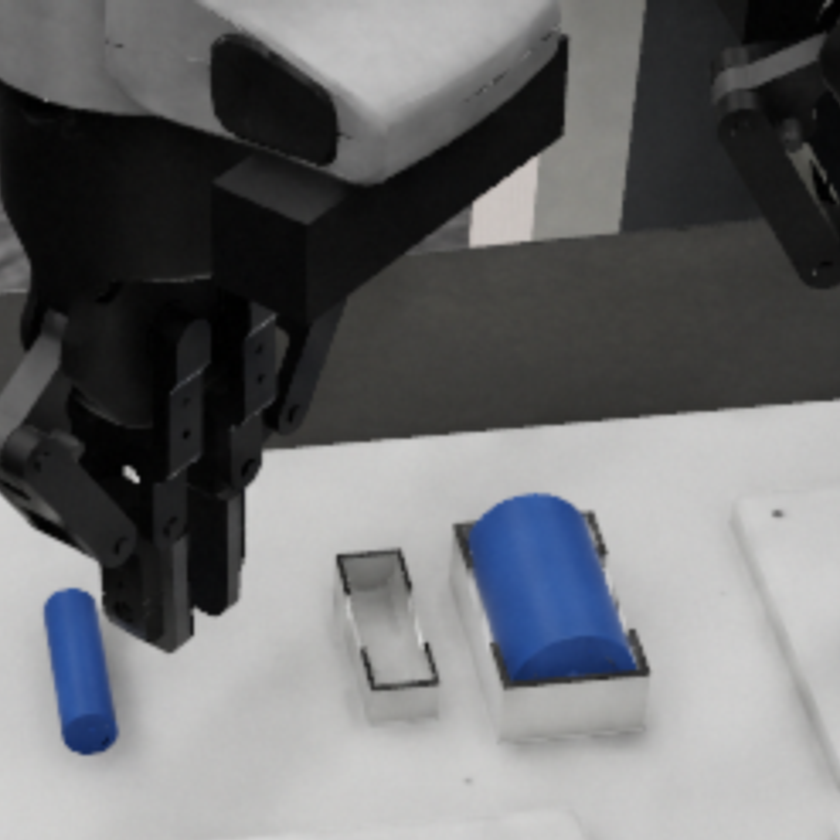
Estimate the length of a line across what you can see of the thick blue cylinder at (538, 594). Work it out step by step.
Real span ~ 3.3 cm
Edges: (486, 613), (604, 571)
Apparent span = sqrt((604 - 486)**2 + (613 - 571)**2) = 125 px
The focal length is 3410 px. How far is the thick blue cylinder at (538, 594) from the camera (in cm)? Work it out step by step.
Distance from the camera = focal length * real span / apparent span = 3410 * 3.3 / 125 = 90.0 cm
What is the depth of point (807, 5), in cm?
113.9
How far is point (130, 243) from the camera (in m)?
0.747
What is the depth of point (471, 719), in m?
0.899
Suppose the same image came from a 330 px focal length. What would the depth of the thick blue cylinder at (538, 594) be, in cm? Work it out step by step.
Distance from the camera = focal length * real span / apparent span = 330 * 3.3 / 125 = 8.7 cm
